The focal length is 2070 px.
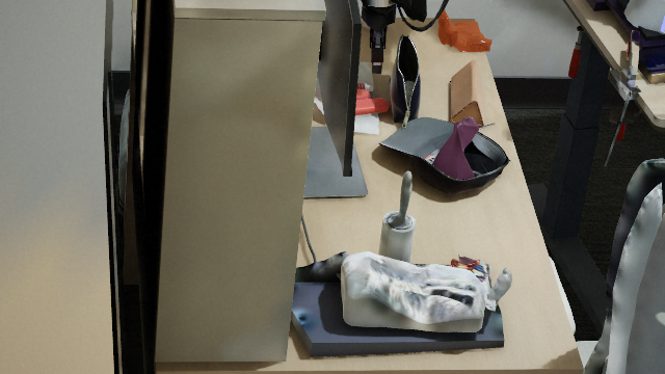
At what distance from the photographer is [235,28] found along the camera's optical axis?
3354mm

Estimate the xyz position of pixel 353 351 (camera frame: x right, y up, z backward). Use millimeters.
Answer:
(39, -305, -3828)

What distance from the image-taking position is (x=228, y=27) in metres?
3.351

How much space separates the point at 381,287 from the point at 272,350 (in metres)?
0.236

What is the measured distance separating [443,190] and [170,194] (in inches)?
34.39

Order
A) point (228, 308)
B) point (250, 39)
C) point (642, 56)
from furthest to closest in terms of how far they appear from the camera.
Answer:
point (642, 56) → point (228, 308) → point (250, 39)

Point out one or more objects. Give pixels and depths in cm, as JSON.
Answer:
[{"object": "grey cap", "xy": [427, 142], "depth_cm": 438.6}, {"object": "dark blue pencil case", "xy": [399, 102], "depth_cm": 441.9}, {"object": "orange plastic bag", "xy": [470, 35], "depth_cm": 472.8}, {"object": "lint roller", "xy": [396, 224], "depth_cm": 398.0}, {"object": "tan glasses case", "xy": [464, 104], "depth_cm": 445.2}]

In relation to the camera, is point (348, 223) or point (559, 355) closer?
point (559, 355)

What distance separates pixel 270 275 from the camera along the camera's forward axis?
144.67 inches

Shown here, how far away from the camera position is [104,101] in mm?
5764

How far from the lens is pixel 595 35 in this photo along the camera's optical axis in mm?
4806

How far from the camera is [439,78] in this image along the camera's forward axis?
4.612 metres

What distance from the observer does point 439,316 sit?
12.615 ft

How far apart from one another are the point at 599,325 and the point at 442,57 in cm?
83.5

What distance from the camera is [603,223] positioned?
5522 mm

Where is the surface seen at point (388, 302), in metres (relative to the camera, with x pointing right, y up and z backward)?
(0.102, -0.214, -3.813)

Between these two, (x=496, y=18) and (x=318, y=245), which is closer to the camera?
(x=318, y=245)

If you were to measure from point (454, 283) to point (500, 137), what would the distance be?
1.981 ft
